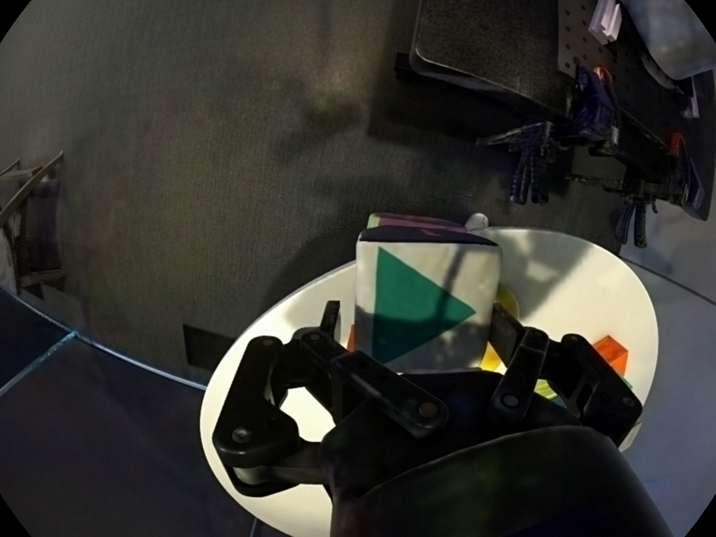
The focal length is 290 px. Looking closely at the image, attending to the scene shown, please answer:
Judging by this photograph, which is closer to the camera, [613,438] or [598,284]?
[613,438]

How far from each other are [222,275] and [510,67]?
3.810ft

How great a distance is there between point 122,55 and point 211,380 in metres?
1.530

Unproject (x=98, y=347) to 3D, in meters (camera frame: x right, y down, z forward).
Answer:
(-1.590, 0.483, 1.242)

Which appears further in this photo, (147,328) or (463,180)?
(147,328)

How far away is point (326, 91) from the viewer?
889 millimetres

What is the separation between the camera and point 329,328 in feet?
0.415

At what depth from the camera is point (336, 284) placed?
31.4cm

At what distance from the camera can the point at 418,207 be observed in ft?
3.318

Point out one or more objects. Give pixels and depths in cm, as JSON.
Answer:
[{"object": "furniture", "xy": [46, 277], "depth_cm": 96.8}]

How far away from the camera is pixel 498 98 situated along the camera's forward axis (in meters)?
0.249

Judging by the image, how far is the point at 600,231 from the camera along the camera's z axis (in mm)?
1011

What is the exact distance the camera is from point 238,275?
110.3 centimetres

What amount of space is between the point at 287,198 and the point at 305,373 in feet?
3.192

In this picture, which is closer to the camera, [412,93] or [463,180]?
[412,93]

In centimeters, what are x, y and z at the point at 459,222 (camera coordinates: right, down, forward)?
(37.6, -17.2, 102.3)

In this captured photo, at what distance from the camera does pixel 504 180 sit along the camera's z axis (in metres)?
0.969

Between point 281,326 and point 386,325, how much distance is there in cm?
21.3
